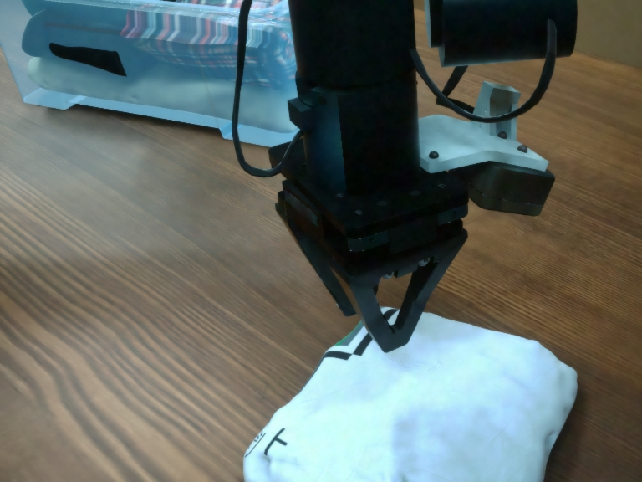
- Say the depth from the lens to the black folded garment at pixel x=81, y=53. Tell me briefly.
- Close to 1.070 m.
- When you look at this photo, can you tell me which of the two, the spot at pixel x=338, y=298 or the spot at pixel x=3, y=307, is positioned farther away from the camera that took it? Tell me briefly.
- I think the spot at pixel x=3, y=307.
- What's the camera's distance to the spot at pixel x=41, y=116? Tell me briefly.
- Estimated at 1.131 m.
